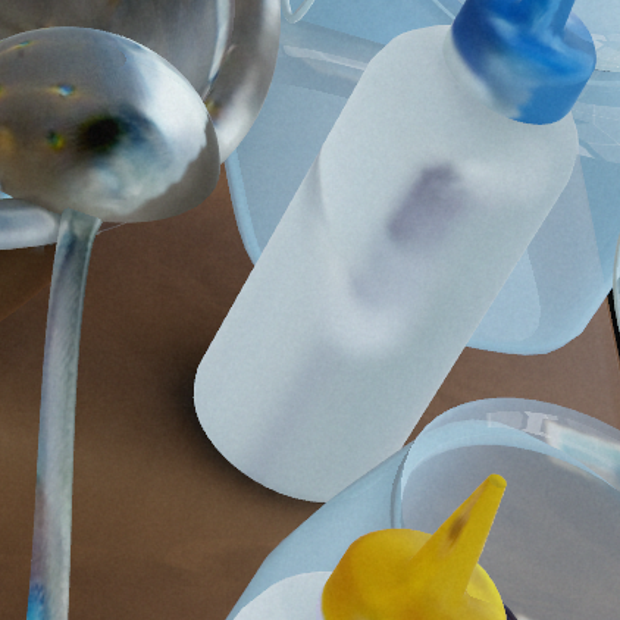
In camera coordinates, the squeeze bottle at (375, 293) has a depth of 33.5 in.
The steel ladle at (146, 122) is at a depth of 30.6 in.
The distance separating the steel ladle at (146, 122) and the spot at pixel (586, 325) is roughly 10.0 in.
In the real scene, the squeeze bottle at (375, 293) and the spot at pixel (425, 237) are separated by 0.8 in, point to point.
In camera coordinates, the spot at pixel (425, 237) has a depth of 33.0 in.
From the spot at pixel (228, 592) to the spot at pixel (199, 193) it is 4.8 in.
The spot at pixel (353, 378) sits 34.1 in from the camera.
From the lens, the spot at pixel (353, 284) is about 33.5 in away.
